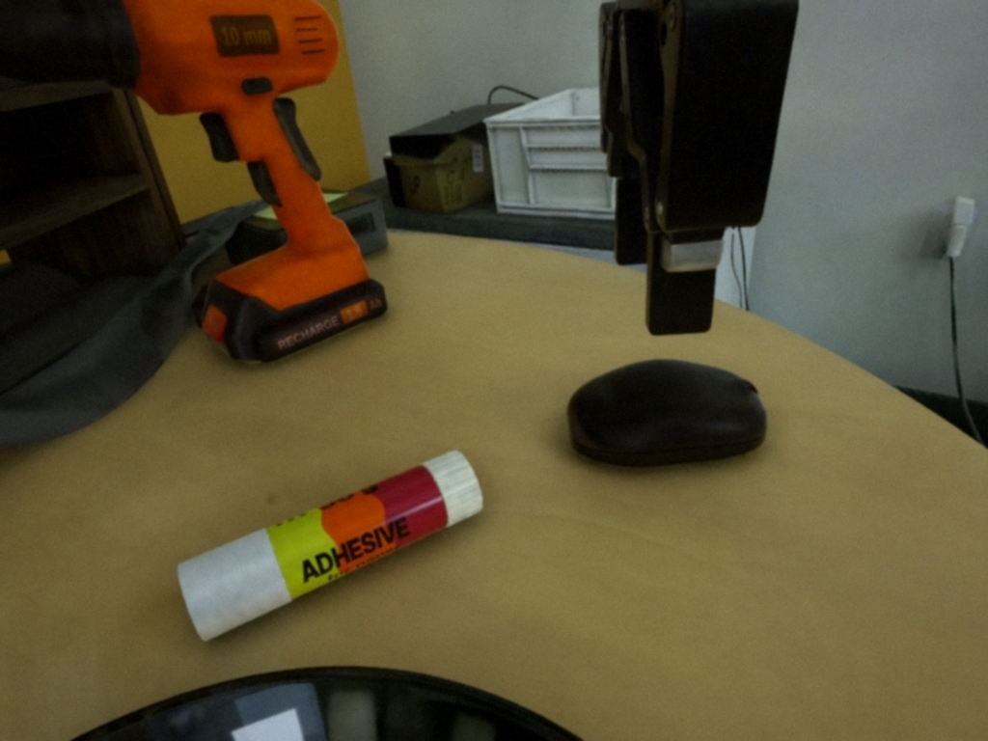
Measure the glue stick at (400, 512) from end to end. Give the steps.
Actual size ≈ 8.1 cm
Endpoints: (278, 564), (477, 480)
Size in pixels = √((477 - 278)² + (564 - 480)²) = 216 px
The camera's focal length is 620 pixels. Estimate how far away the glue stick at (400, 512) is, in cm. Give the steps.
Depth = focal length · actual size / size in pixels = 620 · 8.1 / 216 = 23.2 cm
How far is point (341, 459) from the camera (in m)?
0.31
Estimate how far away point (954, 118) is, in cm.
114.5
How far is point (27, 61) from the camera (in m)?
0.30
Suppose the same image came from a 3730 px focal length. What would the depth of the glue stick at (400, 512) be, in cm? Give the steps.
Depth = focal length · actual size / size in pixels = 3730 · 8.1 / 216 = 139.9 cm
